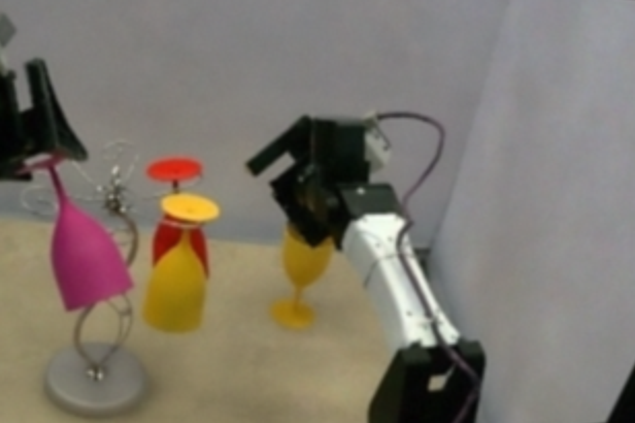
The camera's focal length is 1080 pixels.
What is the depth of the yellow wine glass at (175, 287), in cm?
143.6
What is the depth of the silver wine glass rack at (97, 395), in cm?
161.4
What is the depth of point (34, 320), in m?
1.672
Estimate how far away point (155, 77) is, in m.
1.802
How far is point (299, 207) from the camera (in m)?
1.353
